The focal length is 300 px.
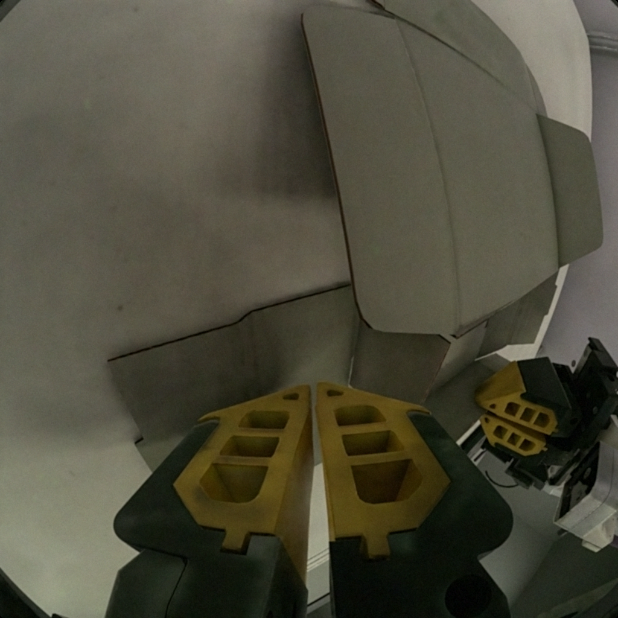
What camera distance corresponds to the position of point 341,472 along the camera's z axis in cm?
4.4

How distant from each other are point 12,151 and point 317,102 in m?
0.07

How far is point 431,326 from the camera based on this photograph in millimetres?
69

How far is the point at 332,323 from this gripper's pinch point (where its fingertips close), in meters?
0.03

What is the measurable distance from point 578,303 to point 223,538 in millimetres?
773

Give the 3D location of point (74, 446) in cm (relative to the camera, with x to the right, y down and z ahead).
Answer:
(-7.2, 4.2, 6.6)

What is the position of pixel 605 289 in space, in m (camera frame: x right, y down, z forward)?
(0.640, -0.041, 0.422)

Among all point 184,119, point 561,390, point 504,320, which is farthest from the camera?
point 504,320

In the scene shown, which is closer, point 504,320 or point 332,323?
point 332,323

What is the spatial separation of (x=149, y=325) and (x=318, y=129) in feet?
0.22

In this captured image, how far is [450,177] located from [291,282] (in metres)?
0.06

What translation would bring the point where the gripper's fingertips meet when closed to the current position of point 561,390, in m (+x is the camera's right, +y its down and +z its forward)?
(0.163, 0.024, 0.046)

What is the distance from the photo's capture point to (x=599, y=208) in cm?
11.7

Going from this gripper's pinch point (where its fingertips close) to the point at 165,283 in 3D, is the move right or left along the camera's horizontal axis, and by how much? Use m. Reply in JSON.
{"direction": "left", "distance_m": 0.035}

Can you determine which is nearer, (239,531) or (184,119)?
(239,531)

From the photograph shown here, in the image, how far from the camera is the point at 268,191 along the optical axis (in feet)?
0.23

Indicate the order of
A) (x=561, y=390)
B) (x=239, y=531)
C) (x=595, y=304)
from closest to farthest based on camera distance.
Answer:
(x=239, y=531) < (x=561, y=390) < (x=595, y=304)

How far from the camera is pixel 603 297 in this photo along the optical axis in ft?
1.40

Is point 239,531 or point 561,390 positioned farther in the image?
point 561,390

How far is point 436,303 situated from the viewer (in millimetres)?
69

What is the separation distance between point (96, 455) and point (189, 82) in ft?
0.35

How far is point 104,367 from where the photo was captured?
6.5 cm

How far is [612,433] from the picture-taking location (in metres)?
0.11

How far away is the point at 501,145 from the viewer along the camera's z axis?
0.09 metres

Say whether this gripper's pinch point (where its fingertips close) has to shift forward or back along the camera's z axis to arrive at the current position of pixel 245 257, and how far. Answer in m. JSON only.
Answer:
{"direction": "back", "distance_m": 0.018}

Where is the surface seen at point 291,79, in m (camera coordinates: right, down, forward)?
(-0.004, -0.058, 0.060)
